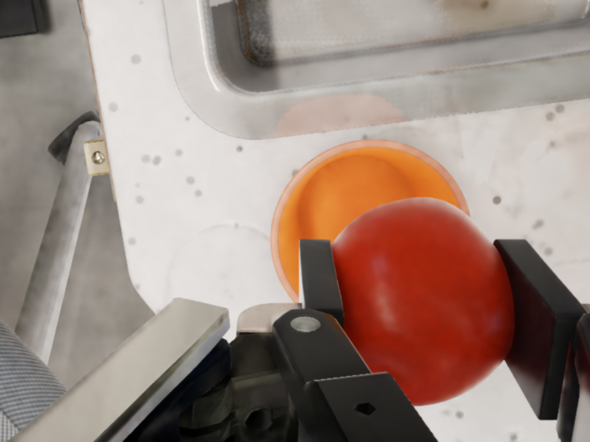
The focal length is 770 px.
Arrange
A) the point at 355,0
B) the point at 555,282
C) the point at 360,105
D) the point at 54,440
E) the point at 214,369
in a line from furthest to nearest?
the point at 355,0, the point at 360,105, the point at 555,282, the point at 214,369, the point at 54,440

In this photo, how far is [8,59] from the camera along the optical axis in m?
0.793

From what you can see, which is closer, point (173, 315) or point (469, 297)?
point (173, 315)

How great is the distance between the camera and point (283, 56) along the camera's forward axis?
12.50 inches

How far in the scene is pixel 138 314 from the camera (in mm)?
853

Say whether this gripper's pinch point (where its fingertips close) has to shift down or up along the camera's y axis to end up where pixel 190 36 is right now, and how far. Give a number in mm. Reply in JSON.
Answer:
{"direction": "up", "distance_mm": 72}

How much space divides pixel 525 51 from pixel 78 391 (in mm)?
219

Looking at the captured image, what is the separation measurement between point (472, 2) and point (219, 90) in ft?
0.408

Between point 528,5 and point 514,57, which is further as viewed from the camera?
point 528,5

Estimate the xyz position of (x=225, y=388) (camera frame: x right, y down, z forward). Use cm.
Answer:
(-1.1, 2.6, 11.6)

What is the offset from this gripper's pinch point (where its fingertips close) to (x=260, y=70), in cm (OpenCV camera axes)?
(-3.9, -7.1, 13.3)

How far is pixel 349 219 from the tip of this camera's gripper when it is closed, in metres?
0.090

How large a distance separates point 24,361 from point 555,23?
30.5cm

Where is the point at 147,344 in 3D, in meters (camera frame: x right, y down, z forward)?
(-0.021, 0.018, 0.108)

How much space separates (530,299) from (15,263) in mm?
778

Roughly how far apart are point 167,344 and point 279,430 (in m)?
0.029

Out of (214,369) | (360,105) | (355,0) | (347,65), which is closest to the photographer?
(214,369)

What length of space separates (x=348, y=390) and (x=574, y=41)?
21.7 cm

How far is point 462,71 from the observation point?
253mm

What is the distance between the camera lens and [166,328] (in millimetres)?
112

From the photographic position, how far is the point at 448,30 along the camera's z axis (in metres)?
0.317

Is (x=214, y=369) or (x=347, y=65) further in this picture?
(x=347, y=65)

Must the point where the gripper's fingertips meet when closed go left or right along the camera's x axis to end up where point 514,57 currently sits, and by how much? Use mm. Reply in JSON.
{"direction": "right", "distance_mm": 48}

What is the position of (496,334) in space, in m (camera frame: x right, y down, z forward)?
(0.039, 0.022, 0.149)

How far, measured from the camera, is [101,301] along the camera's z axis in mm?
849

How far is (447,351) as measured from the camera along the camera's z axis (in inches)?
5.74

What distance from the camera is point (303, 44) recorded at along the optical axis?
0.317 m
